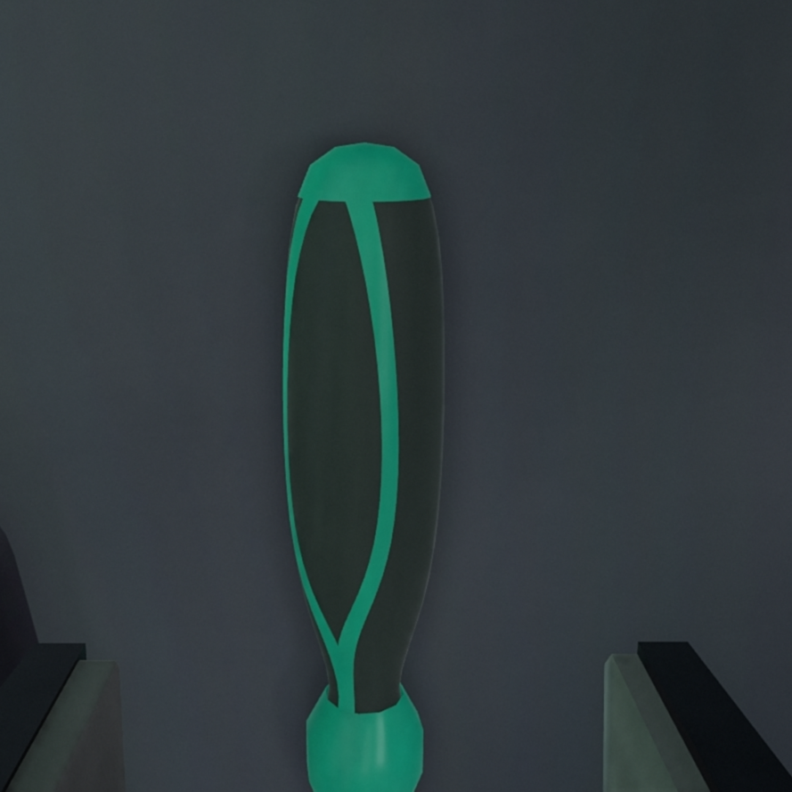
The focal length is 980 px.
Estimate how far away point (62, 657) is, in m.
0.08
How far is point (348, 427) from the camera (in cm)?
11.4
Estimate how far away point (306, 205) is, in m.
0.11
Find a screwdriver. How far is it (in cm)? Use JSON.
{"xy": [355, 424], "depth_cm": 11.3}
